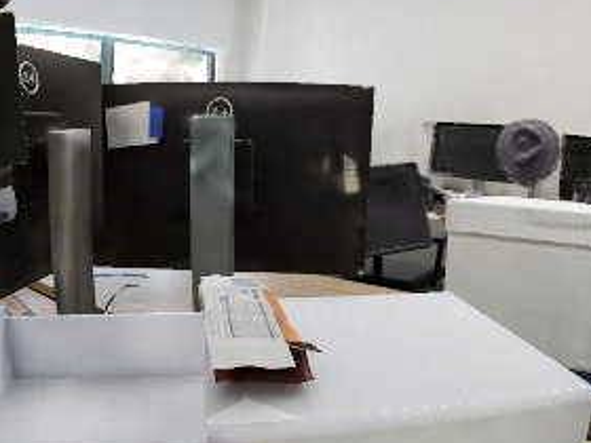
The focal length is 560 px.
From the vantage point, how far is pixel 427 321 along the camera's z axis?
0.292 m

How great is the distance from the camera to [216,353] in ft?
0.653

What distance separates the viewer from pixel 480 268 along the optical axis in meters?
0.855

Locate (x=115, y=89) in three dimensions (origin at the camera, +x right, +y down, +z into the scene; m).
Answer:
(-0.327, -0.238, 0.950)

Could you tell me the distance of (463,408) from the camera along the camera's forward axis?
19.2cm

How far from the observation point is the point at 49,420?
268 mm

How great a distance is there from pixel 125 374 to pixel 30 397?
0.063 m

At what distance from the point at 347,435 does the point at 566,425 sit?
0.316ft

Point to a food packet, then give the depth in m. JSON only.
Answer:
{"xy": [233, 306], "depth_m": 0.255}

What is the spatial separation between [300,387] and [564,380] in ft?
0.369

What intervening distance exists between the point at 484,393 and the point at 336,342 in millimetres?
81

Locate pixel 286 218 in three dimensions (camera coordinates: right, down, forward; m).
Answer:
(-0.017, -0.006, 0.966)

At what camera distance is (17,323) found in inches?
12.29

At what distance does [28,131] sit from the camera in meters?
0.659

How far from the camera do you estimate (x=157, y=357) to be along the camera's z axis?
1.079ft
